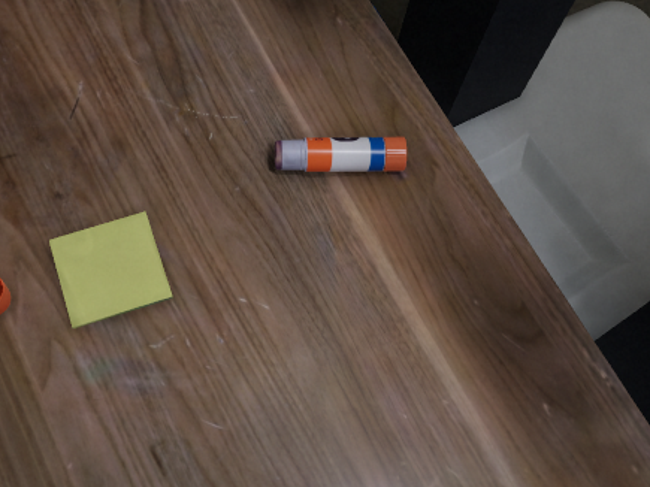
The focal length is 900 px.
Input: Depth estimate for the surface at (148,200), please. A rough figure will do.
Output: about 71 cm
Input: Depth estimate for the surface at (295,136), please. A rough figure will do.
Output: about 74 cm
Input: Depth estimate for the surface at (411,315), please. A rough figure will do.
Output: about 70 cm
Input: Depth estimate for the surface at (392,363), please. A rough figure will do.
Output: about 68 cm
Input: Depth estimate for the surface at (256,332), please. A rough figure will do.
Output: about 68 cm
